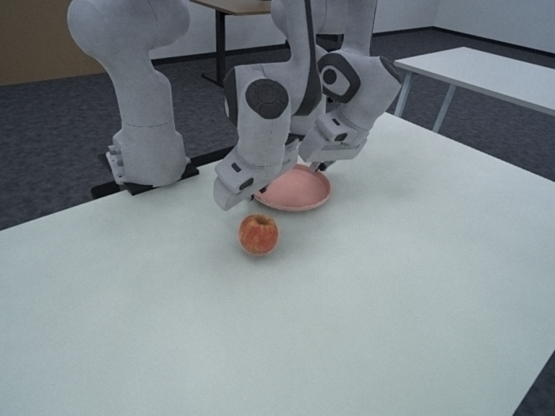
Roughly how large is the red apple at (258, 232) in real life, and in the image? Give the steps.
True size ≈ 7.7 cm
Edge pixels: (258, 213), (258, 255)
Apparent size = 255 − 213 = 42 px
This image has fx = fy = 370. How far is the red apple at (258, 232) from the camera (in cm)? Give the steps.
Distance = focal length × true size / apparent size = 370 × 7.7 / 42 = 67.8 cm
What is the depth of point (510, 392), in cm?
52.3
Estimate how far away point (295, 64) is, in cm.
66.4
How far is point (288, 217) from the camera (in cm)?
81.1
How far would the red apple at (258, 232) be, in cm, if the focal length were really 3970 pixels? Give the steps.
Distance = focal length × true size / apparent size = 3970 × 7.7 / 42 = 727.8 cm
